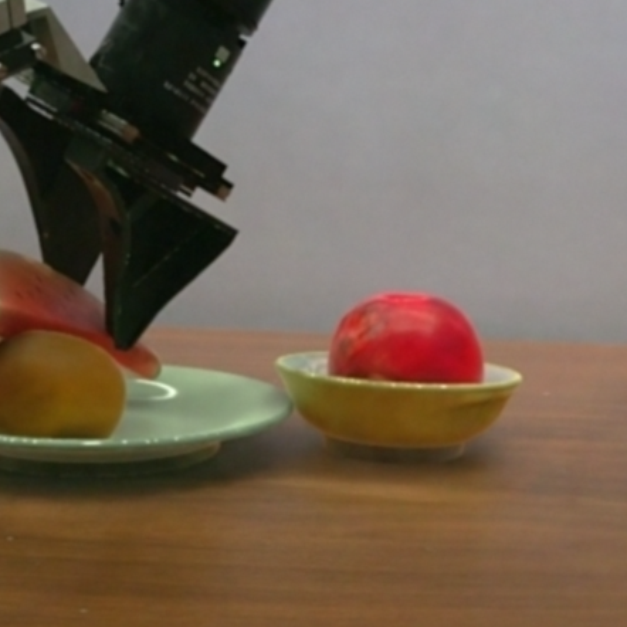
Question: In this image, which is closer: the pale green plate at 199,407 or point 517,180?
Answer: The pale green plate at 199,407 is the nearer one.

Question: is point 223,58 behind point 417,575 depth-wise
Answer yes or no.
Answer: Yes.

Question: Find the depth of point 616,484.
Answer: Roughly 0.549 metres from the viewpoint.

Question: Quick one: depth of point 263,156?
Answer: It's 0.987 metres away.

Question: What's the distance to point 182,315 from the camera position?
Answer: Roughly 1.006 metres from the viewpoint.

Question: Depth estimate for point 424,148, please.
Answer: Around 0.980 metres.

